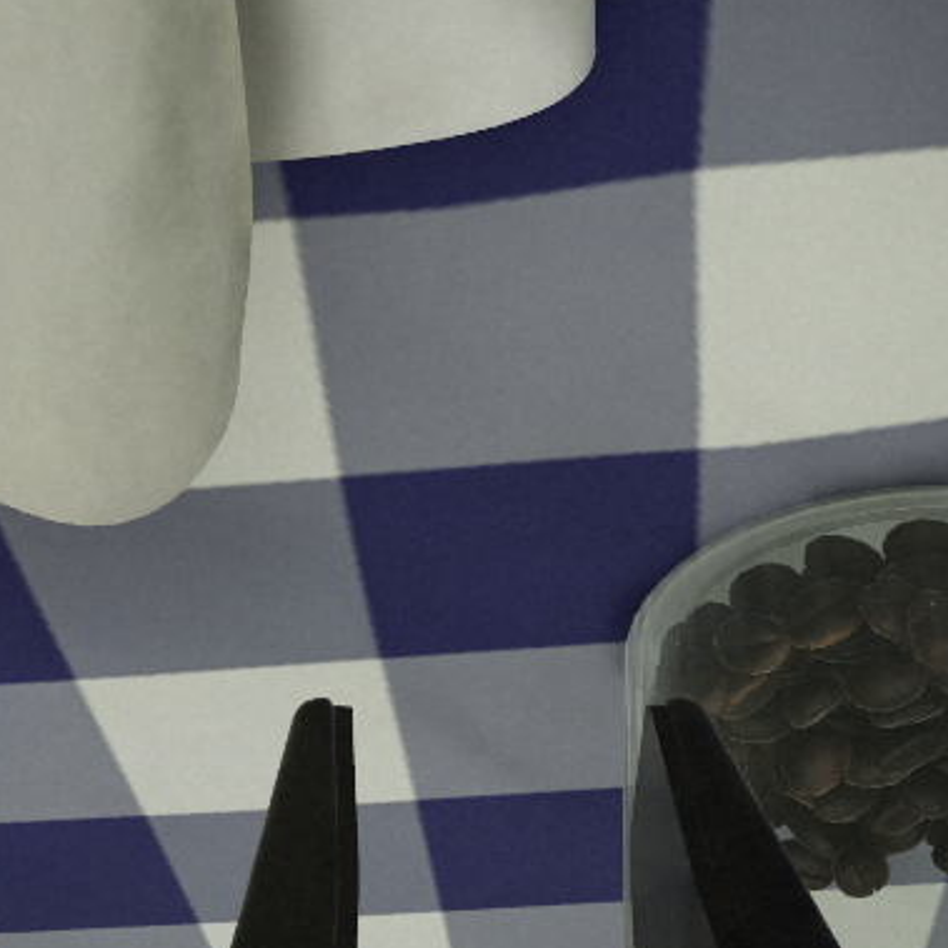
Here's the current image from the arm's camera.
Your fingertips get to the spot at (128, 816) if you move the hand 1 inch left, 5 inches down and 5 inches forward.
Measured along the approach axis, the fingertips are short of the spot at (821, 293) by 3 inches.
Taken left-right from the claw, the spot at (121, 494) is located 1 inch left.
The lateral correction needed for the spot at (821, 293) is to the right.
